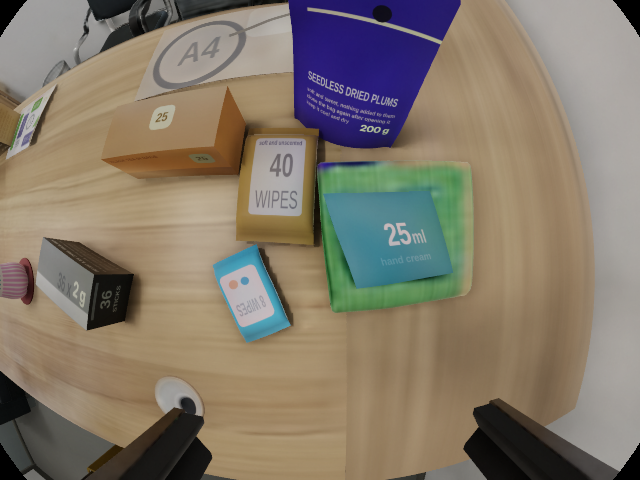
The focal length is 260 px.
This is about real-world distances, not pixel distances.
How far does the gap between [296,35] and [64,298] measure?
0.374 metres

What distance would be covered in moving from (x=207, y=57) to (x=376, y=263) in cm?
37.9

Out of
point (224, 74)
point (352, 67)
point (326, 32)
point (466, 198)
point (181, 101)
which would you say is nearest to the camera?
point (326, 32)

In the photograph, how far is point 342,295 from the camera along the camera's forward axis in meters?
0.244

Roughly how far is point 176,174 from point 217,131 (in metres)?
0.107

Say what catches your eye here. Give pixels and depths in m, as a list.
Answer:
- light blue pack (269, 317): 0.251 m
- teal flat sachet (386, 220): 0.249 m
- coffee box (78, 269): 0.201 m
- long orange box (196, 135): 0.210 m
- flat rectangular sheet (222, 45): 0.306 m
- gold pack (278, 194): 0.252 m

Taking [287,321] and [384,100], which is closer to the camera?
[384,100]

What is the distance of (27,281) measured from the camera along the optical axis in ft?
0.848

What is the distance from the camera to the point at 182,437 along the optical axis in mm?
53

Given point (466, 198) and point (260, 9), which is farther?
point (260, 9)

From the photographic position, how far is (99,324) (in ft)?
0.710

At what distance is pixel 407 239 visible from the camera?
0.246m

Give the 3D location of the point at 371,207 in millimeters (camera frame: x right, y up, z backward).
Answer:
(50, 32, -251)

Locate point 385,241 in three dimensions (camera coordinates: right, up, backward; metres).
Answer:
(0.063, -0.001, -0.246)

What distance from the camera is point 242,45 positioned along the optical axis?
0.306m

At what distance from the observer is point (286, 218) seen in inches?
9.83

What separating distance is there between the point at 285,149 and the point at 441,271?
0.666 feet

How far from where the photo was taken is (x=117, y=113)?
0.702 feet
